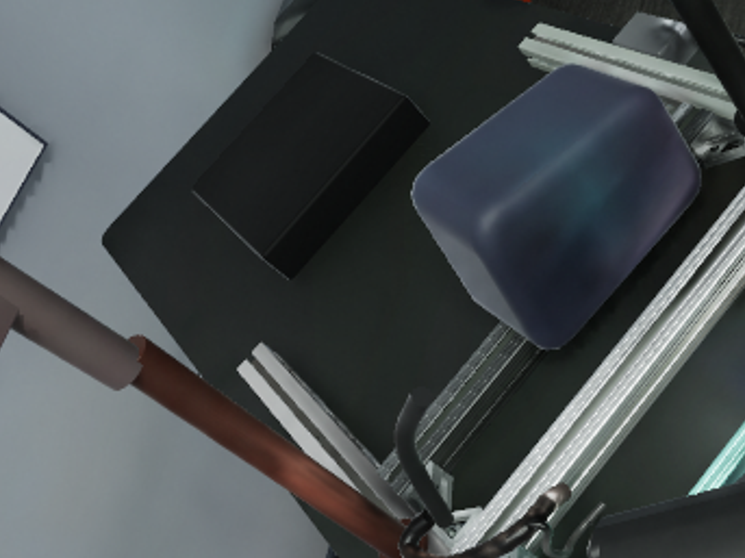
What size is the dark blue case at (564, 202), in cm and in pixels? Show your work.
Physical size ≈ 21.5 cm
Edge pixels: (460, 281), (672, 121)
Size in pixels = √((672 - 460)² + (281 - 121)²) = 266 px
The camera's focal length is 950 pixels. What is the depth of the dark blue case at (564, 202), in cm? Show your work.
Depth = focal length · physical size / size in pixels = 950 · 21.5 / 266 = 76.8 cm
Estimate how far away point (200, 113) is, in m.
1.679
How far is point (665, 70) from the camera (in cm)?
90.3
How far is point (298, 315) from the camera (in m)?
1.044
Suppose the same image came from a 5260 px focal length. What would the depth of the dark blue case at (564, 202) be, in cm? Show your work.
Depth = focal length · physical size / size in pixels = 5260 · 21.5 / 266 = 425.2 cm
